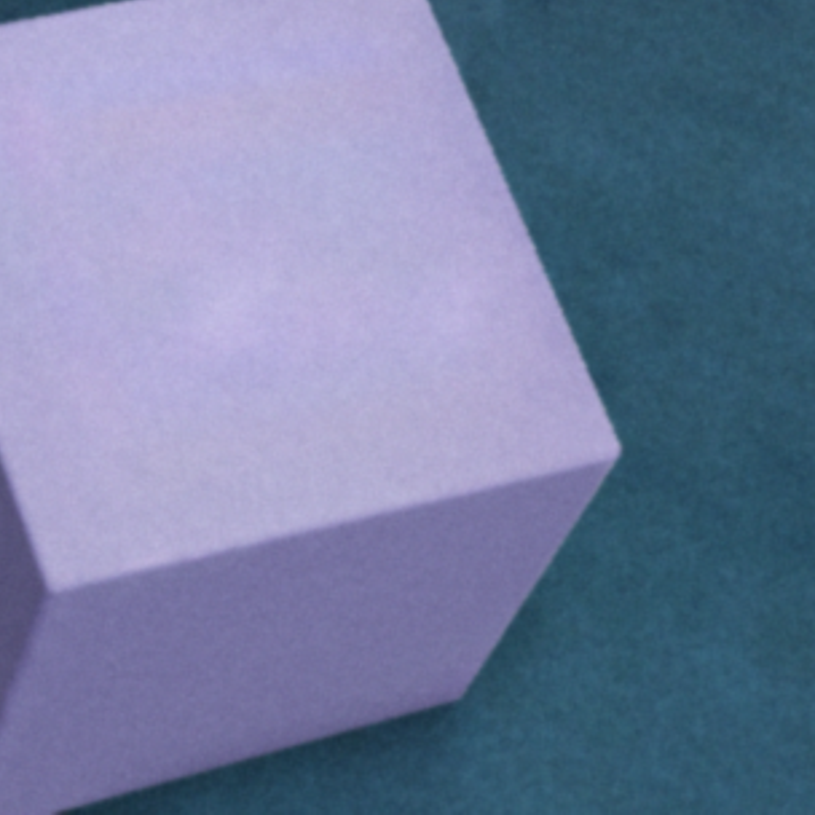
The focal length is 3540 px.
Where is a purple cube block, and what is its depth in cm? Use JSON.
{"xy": [344, 387], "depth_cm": 40.5}
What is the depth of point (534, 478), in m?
0.406
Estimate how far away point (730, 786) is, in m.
0.469
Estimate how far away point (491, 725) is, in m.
0.465
